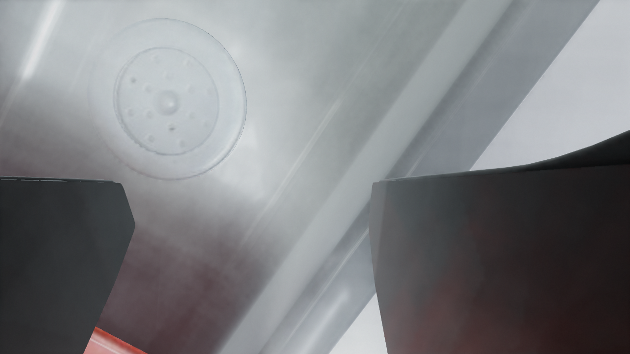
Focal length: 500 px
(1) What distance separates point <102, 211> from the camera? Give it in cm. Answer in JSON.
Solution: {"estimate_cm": 8.4}
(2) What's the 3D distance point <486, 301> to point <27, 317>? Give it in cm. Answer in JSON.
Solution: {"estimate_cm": 5.7}
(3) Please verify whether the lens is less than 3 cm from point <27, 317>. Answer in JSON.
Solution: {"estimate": false}
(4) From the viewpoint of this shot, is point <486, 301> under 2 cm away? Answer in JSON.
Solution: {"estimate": false}
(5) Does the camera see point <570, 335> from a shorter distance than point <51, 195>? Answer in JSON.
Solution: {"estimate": true}
